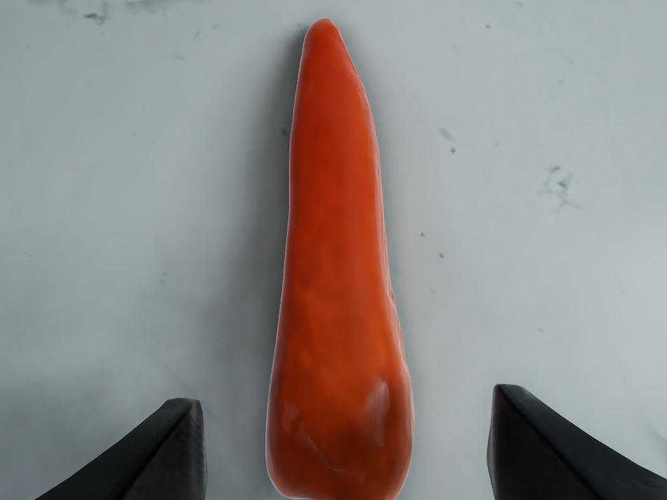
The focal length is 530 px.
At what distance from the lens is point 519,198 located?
166 mm

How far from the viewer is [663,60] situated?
6.72 inches

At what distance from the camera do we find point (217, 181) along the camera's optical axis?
17.0 centimetres

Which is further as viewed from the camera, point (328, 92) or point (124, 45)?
point (124, 45)

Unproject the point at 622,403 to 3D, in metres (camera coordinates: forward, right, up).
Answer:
(0.157, 0.089, -0.047)

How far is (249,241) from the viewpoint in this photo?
0.167 m

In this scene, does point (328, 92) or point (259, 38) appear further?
point (259, 38)

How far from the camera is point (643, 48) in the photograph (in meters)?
0.171

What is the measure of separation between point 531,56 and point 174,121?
0.119m

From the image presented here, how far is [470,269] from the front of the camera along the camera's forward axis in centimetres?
16.4

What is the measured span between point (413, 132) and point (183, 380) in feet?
0.346

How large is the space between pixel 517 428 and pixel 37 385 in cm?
13.9

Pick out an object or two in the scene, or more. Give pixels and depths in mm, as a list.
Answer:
- orange carrot [356,406]: 123 mm

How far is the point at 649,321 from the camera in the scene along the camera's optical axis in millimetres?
160

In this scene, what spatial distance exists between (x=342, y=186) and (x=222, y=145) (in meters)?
0.051

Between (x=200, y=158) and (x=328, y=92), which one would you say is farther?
(x=200, y=158)

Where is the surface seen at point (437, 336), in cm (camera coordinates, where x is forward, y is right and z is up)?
(16.1, 3.2, -2.7)

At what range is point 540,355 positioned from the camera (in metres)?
0.160
